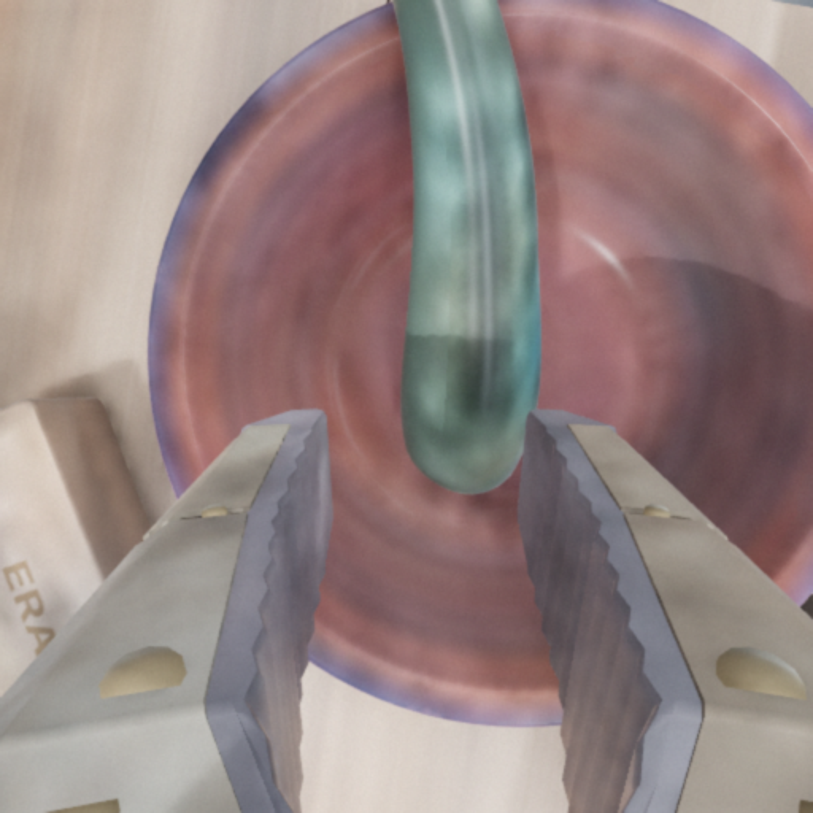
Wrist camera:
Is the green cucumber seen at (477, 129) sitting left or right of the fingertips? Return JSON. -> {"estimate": "right"}
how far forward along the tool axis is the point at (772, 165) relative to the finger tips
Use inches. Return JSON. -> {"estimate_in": 2}
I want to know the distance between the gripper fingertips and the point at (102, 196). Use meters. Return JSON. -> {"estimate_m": 0.15}
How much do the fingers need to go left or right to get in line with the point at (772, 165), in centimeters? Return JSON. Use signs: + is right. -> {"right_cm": 8}
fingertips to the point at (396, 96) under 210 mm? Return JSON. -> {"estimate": true}
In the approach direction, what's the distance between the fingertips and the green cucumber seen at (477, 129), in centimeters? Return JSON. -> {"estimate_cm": 4}
